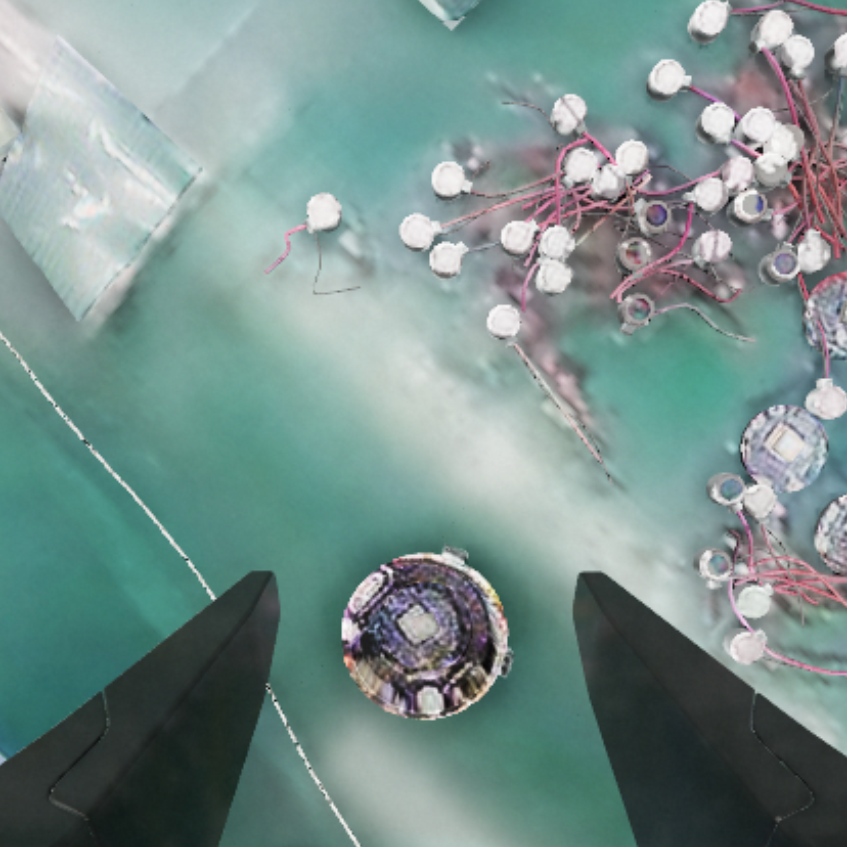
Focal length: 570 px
- fingertip-to-clear plastic bag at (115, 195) distance: 0.118 m
- fingertip-to-shallow round cup at (420, 696) distance: 0.046 m
- fingertip-to-spot at pixel (604, 27) distance: 0.142 m
- fingertip-to-spot at pixel (823, 383) distance: 0.110 m
